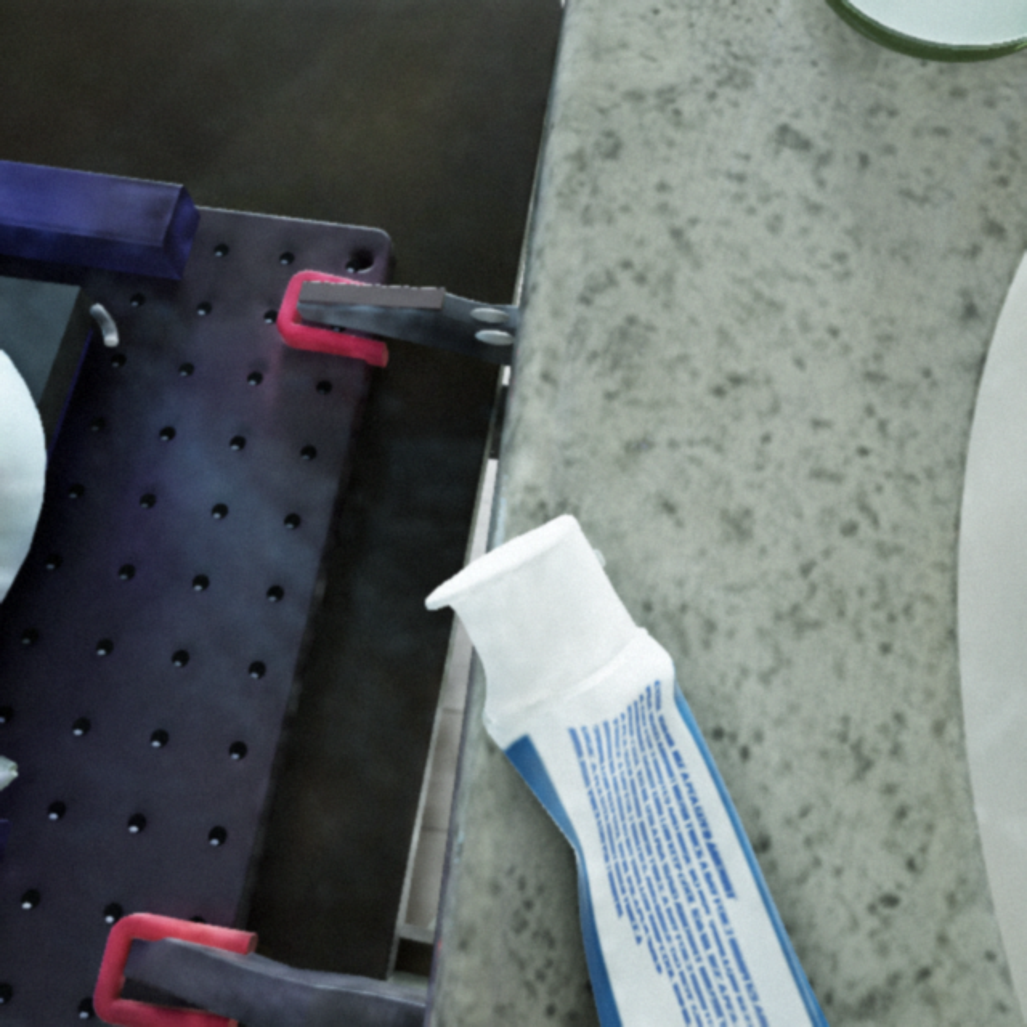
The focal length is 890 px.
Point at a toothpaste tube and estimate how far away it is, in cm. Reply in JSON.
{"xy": [607, 766], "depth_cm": 15.1}
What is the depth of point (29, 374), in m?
0.28
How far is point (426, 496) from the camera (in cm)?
31.4
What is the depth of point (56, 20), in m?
0.38
